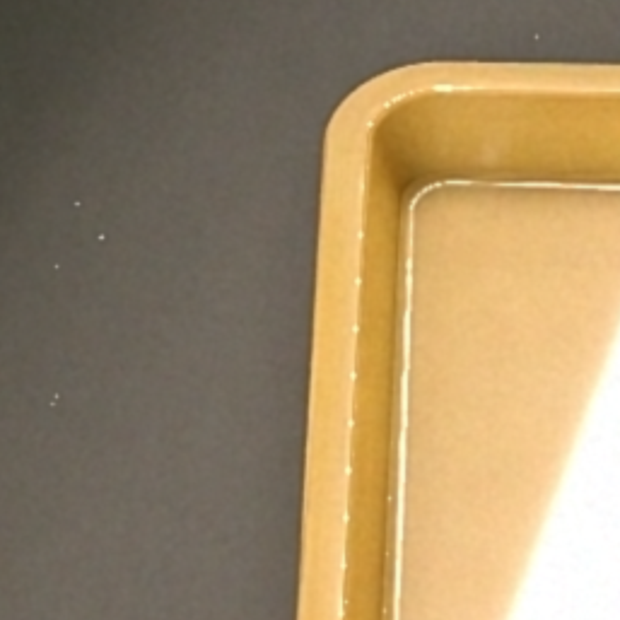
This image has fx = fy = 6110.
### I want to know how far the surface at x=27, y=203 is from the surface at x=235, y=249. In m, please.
0.07 m

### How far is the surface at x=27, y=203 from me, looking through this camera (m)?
1.94 m

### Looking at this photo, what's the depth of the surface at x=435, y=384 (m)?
1.88 m

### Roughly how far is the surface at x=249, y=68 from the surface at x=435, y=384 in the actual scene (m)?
0.16 m

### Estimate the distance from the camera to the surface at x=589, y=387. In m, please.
1.87 m

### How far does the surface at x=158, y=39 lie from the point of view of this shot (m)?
1.99 m

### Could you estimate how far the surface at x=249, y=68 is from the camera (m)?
1.98 m

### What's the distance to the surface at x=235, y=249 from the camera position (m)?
1.92 m

